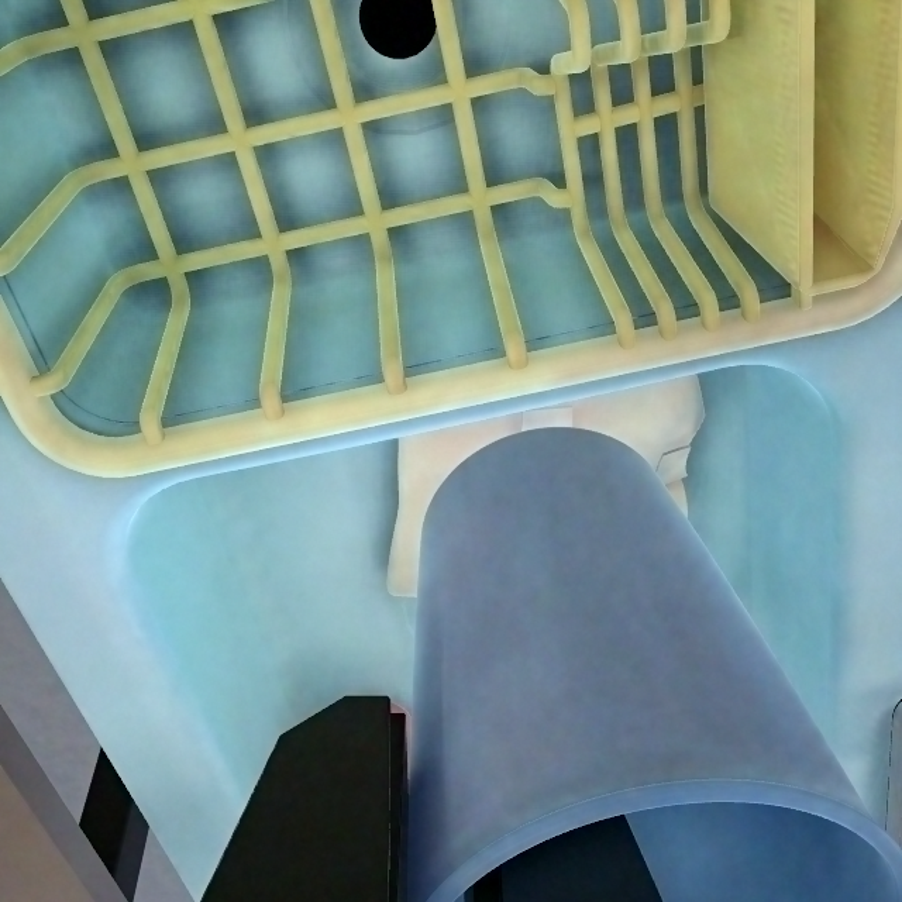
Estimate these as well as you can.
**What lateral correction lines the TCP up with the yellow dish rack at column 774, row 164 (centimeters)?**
6.3 to the right

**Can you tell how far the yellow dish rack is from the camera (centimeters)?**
19.3

